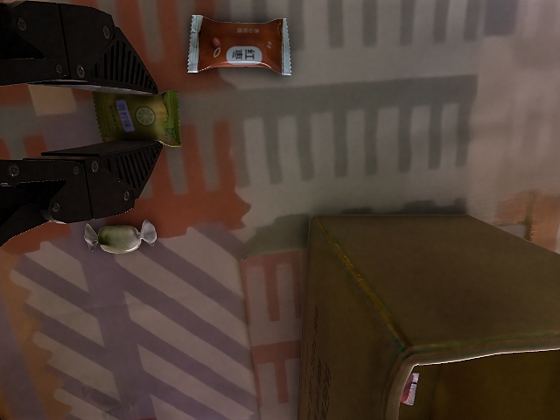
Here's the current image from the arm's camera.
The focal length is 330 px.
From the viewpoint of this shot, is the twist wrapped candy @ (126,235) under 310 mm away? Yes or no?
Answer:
yes
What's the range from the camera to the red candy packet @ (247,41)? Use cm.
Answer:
20.3 cm
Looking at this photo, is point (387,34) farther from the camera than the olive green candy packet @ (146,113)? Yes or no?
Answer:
yes
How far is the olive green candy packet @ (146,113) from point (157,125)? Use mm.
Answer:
9 mm
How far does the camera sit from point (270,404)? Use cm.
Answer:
30.6 cm
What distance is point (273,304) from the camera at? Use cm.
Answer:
27.6 cm
